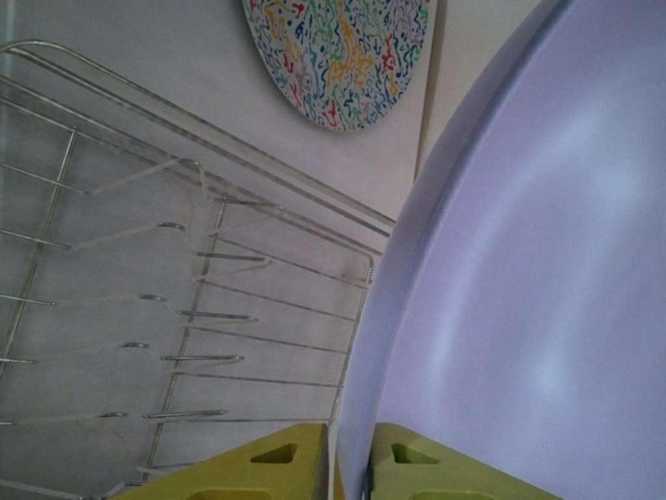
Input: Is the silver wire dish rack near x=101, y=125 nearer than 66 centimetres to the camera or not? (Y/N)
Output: Y.
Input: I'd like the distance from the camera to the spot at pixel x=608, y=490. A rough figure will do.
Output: Somewhere near 16 centimetres.
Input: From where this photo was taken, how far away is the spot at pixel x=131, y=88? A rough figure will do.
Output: 22 centimetres from the camera.
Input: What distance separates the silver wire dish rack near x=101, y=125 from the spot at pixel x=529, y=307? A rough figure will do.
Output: ~22 centimetres
